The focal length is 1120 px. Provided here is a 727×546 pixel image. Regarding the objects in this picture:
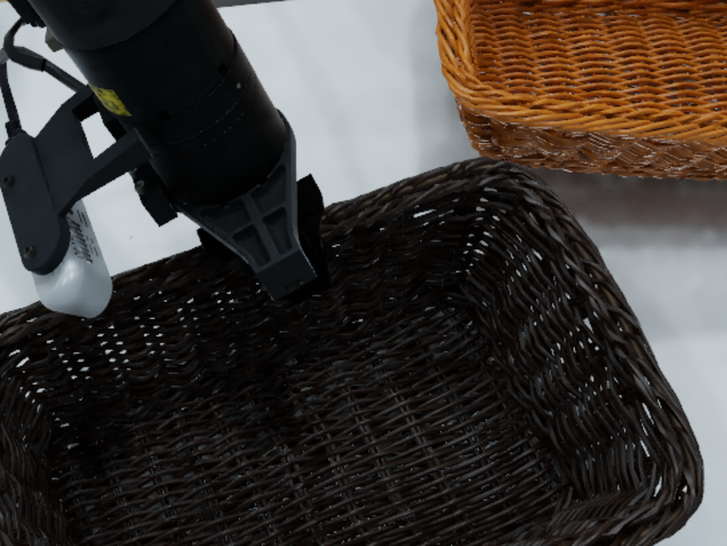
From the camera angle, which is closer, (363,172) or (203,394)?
(203,394)

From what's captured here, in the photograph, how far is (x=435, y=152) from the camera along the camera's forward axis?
2.228ft

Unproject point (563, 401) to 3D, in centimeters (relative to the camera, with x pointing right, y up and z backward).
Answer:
(9.7, -6.2, -54.6)

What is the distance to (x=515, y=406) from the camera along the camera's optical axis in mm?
576

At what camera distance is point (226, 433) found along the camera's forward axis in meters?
0.562

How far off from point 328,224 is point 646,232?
0.220 meters

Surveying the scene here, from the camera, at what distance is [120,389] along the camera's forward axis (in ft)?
1.790

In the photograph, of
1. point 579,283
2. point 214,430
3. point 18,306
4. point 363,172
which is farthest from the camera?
point 363,172

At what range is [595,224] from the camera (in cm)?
65.7

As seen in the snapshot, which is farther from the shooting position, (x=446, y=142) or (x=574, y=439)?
(x=446, y=142)

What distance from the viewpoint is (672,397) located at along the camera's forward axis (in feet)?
1.607

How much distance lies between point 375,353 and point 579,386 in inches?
4.45

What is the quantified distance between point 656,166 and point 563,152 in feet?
0.220

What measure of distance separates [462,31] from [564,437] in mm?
213

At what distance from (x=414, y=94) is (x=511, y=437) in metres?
0.240

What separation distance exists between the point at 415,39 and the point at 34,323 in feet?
1.115

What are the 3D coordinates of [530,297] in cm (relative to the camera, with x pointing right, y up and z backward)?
(8.1, -1.2, -55.3)

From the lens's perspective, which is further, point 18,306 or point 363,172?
point 363,172

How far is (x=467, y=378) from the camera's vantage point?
1.915 feet

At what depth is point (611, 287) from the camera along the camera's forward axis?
0.512 m

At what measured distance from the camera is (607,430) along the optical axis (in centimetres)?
52.1

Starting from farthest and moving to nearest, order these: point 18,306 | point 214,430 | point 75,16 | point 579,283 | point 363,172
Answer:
point 363,172 > point 18,306 > point 214,430 > point 579,283 > point 75,16

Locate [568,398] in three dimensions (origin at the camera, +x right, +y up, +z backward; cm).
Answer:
(9.8, -6.0, -54.2)
